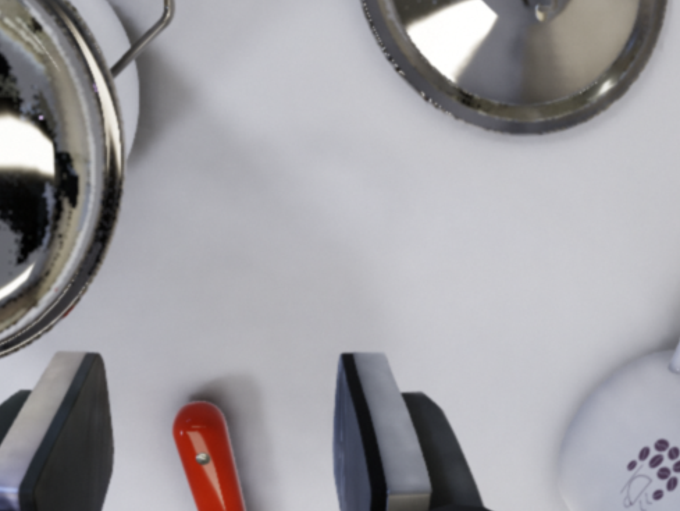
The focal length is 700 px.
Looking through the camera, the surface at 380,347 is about 226 millimetres away.
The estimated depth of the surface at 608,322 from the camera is 235 millimetres.
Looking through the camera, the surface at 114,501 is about 234 millimetres away.
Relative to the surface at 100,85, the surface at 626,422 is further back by 97 millimetres.
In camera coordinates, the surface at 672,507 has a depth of 183 millimetres.
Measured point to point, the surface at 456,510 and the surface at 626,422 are 178 millimetres apart.
